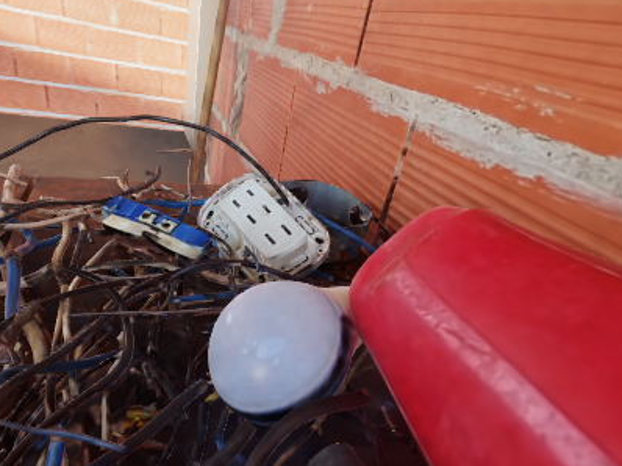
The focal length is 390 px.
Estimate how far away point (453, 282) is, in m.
0.132
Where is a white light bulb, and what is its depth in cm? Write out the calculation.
Position in the image: (291, 352)
Edges: (268, 282), (297, 407)
Apparent span = sqrt((297 - 268)^2 + (407 - 282)^2) = 128 px
True span ≈ 5.4 cm
Depth = focal length * true span / apparent span = 390 * 5.4 / 128 = 16.5 cm
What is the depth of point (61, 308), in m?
0.198
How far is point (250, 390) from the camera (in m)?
0.150
